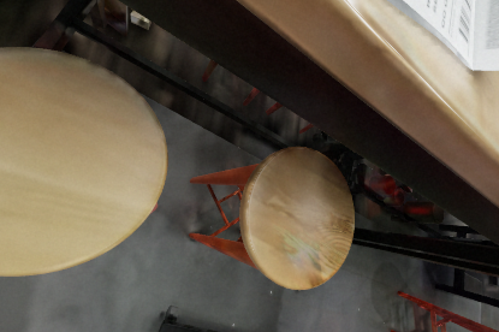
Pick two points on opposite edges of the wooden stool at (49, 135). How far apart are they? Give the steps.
True size ≈ 32.5 cm
Opposite edges: (49, 49), (49, 273)
Size in pixels = 273 − 49 = 224 px
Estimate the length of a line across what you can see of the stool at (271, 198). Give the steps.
True size ≈ 26.9 cm
Opposite edges: (271, 153), (271, 281)
Size in pixels = 281 − 153 = 128 px
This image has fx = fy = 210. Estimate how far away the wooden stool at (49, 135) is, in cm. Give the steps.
Distance = focal length × true size ÷ size in pixels = 210 × 32.5 ÷ 224 = 30.5 cm
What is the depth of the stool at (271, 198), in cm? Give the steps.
Distance = focal length × true size ÷ size in pixels = 210 × 26.9 ÷ 128 = 44.1 cm
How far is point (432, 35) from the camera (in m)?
0.15
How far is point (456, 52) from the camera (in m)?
0.17
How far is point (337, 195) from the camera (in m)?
0.53
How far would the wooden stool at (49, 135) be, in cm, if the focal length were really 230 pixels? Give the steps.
Distance = focal length × true size ÷ size in pixels = 230 × 32.5 ÷ 224 = 33.4 cm
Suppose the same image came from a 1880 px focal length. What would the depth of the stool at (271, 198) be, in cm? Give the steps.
Distance = focal length × true size ÷ size in pixels = 1880 × 26.9 ÷ 128 = 395.1 cm
